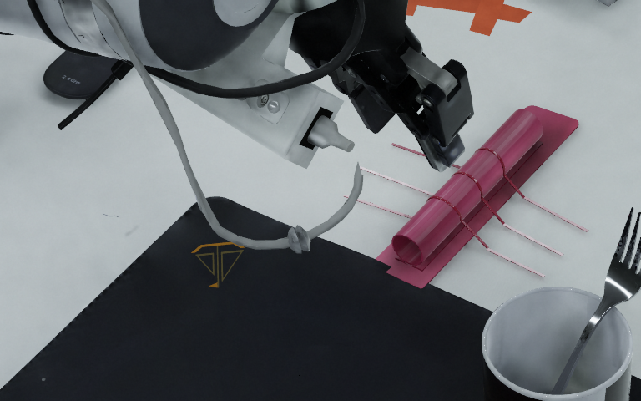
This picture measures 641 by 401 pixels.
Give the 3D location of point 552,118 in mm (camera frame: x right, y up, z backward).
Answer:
(170, 60, -1461)

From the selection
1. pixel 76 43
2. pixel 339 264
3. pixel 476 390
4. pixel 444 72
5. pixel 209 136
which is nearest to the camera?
pixel 76 43

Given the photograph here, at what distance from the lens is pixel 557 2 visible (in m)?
1.565

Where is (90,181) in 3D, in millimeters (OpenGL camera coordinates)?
(-167, 14, -1457)

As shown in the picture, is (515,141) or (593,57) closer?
(515,141)

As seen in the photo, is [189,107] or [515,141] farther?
[189,107]

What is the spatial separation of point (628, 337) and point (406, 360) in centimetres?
18.6

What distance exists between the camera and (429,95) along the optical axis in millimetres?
1030

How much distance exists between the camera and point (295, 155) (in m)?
0.957

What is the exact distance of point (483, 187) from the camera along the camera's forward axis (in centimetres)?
138.6

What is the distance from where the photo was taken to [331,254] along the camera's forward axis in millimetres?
1378

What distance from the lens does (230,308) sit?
134.8 centimetres

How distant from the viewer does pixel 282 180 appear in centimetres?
144.1

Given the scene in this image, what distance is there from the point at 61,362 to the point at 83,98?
268mm

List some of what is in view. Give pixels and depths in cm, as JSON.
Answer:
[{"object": "silver fork", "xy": [625, 281], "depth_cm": 117.3}, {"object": "dark pink roll", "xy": [503, 153], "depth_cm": 140.1}]

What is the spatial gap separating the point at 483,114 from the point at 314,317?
23.4 cm

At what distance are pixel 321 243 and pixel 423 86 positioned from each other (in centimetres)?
35.5

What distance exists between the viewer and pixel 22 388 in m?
1.311
